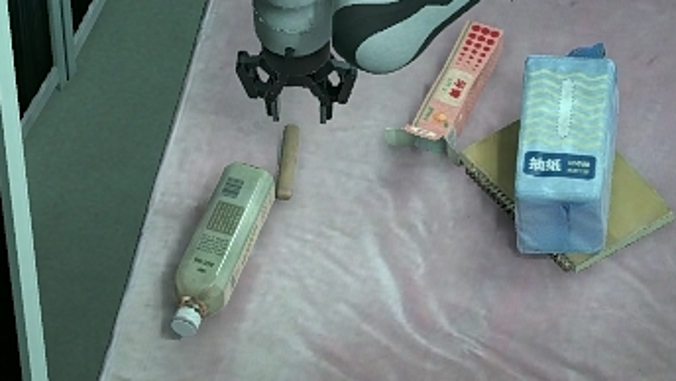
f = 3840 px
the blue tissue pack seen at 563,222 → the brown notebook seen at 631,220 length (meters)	0.10
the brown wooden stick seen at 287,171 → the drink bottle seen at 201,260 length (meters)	0.19
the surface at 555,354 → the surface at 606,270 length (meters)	0.13
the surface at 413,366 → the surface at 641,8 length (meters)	0.59
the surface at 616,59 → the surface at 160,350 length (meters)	0.67
